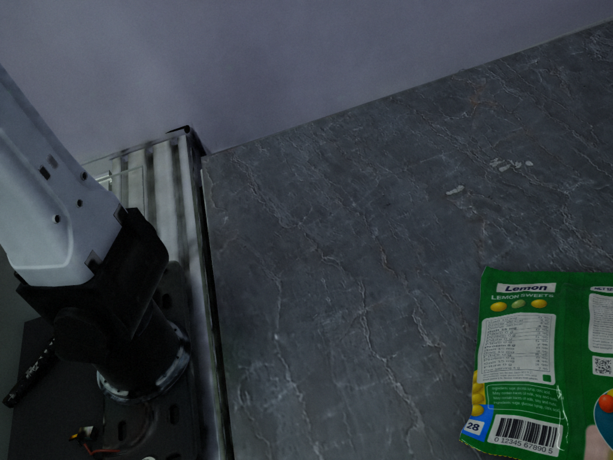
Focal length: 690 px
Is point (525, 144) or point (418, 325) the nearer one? Point (418, 325).
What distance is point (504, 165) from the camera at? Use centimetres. 62 cm.
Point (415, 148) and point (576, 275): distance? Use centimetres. 22 cm.
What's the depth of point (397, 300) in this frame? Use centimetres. 55 cm.
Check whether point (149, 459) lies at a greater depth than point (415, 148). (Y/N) N.
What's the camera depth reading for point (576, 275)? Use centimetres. 50 cm.
